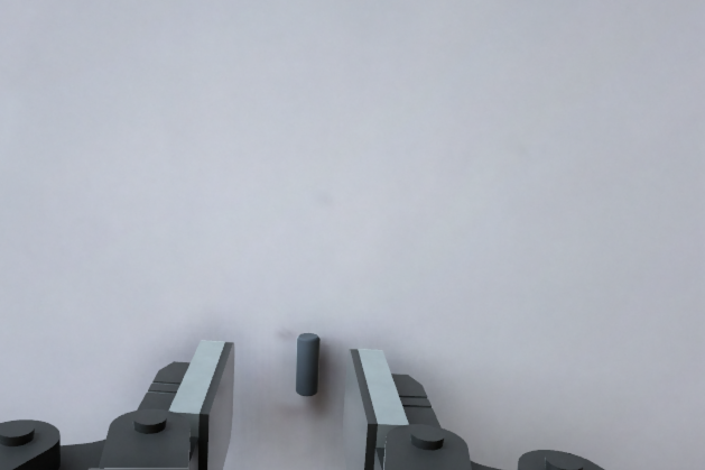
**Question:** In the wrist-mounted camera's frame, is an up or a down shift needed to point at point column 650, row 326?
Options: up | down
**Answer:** up

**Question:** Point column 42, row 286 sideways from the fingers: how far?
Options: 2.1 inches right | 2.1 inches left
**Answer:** 2.1 inches left

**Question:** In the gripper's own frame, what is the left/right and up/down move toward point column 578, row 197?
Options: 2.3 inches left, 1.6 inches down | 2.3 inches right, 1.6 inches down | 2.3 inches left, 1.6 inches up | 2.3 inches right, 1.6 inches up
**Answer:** 2.3 inches right, 1.6 inches up

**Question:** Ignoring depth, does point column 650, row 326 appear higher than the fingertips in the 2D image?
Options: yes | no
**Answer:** yes

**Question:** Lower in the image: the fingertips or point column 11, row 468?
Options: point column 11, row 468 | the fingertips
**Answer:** point column 11, row 468

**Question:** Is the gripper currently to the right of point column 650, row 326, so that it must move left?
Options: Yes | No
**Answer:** No

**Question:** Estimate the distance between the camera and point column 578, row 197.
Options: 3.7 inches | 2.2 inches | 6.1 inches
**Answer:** 6.1 inches

